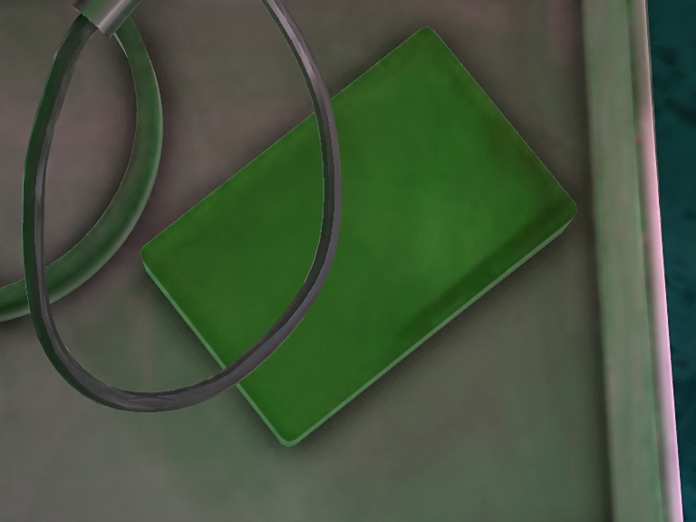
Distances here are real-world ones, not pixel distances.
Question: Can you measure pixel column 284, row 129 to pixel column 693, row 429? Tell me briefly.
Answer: Roughly 10.9 centimetres in a straight line.

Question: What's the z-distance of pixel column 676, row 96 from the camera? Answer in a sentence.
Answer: I'd say 52.1 centimetres.

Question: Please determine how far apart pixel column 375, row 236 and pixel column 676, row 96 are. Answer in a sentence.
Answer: My estimate is 7.9 centimetres.

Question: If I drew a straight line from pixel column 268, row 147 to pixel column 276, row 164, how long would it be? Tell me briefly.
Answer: Just about 2.6 centimetres.

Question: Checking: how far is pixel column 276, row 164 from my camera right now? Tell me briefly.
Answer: Looks like 49.2 centimetres.

